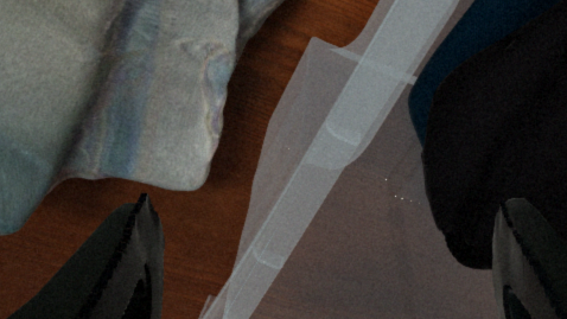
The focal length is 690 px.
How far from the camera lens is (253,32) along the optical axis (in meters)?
0.285

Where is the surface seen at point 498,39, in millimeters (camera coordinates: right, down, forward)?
(85, -48, 263)

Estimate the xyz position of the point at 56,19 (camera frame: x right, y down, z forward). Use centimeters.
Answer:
(-8.1, -5.1, 25.4)

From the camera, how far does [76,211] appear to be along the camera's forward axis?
39.0 centimetres

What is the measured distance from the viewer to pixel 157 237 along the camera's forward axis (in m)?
0.135

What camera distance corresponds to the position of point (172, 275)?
0.423 m

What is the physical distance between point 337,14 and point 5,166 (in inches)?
5.90

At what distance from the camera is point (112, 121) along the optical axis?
0.293m

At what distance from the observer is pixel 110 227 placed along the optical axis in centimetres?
12.0

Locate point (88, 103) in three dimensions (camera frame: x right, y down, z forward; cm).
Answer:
(-7.6, -2.3, 28.1)

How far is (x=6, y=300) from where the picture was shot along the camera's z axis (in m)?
0.444

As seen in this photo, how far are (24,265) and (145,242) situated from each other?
1.058 feet

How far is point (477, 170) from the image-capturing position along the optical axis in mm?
272

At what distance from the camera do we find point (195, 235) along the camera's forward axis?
399 millimetres
